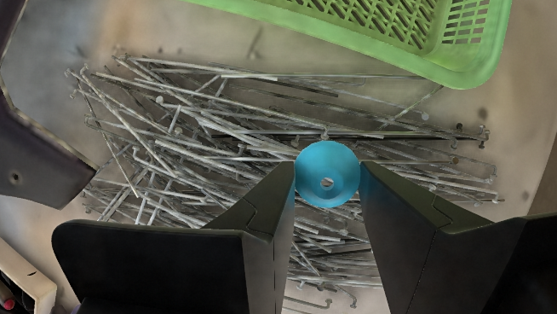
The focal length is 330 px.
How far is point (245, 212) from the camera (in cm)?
6.8
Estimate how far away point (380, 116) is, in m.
0.229
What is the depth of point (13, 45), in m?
0.250
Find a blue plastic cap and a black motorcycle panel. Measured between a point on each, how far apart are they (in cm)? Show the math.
Blue plastic cap: at (345, 166), depth ≈ 10.1 cm
Black motorcycle panel: at (31, 160), depth ≈ 18.4 cm
Gap across the image ≈ 19.5 cm
Depth gap = 18.4 - 10.1 = 8.3 cm
Distance = sqrt(gap across the image^2 + depth gap^2) = sqrt(19.5^2 + 8.3^2) = 21.2 cm
